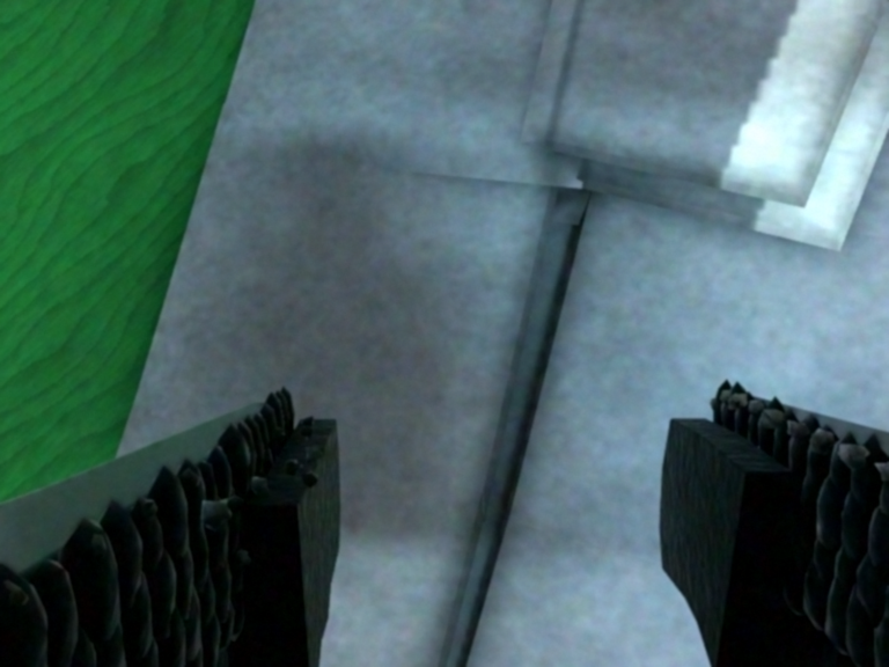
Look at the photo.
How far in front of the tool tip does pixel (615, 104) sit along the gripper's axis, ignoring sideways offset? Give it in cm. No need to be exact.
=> 12 cm
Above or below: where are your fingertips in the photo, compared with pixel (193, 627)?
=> Above
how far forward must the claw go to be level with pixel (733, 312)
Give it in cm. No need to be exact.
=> 10 cm
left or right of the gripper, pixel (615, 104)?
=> Right
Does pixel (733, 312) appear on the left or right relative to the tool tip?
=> Right
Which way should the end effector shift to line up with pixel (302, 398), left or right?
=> Left
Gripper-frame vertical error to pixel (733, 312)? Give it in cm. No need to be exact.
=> 3 cm down
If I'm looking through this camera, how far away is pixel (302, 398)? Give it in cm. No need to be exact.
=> 19 cm
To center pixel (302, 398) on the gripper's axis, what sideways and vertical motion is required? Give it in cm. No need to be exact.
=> 3 cm left / 5 cm down
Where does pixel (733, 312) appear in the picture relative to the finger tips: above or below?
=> Above
